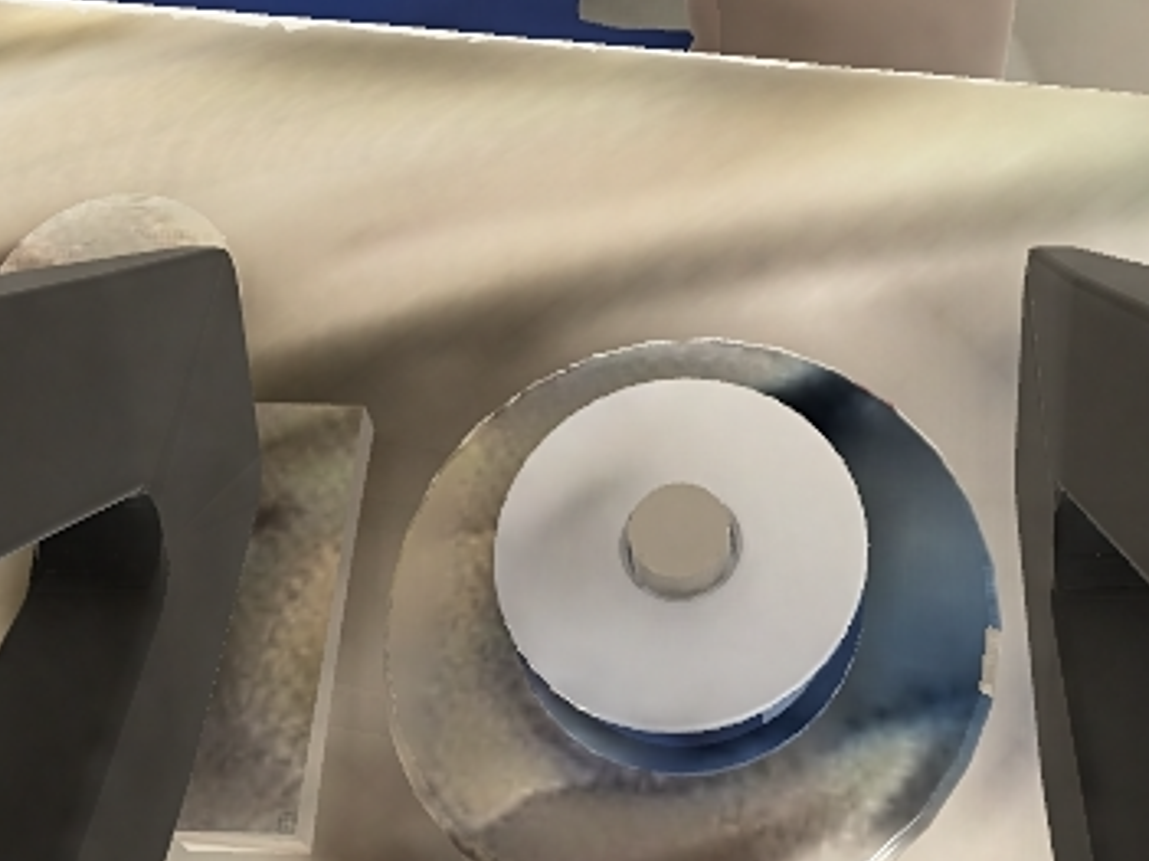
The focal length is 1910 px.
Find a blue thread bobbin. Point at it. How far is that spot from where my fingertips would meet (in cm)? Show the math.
Where the fingertips would meet: pixel (635, 364), depth: about 9.9 cm
Blue thread bobbin: pixel (728, 712), depth: about 10.2 cm
Forward = object depth - fingertip depth = 10.2 - 9.9 = 0.3 cm
Right of the fingertips: about 0.5 cm
Down from the fingertips: about 1.9 cm
Distance = sqrt(forward^2 + right^2 + down^2) = sqrt(0.3^2 + 0.5^2 + 1.9^2) = 2.0 cm
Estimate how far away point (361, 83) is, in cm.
14.8
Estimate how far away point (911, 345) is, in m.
0.129
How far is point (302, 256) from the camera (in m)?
0.132
